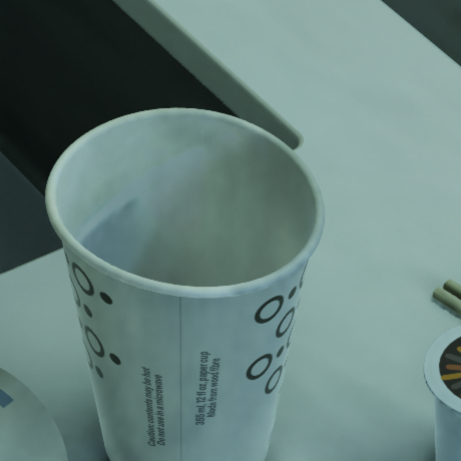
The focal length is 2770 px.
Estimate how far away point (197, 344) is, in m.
0.914
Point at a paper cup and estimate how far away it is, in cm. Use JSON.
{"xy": [153, 200], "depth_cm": 97.7}
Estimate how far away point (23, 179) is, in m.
1.366
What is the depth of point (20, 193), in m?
1.357
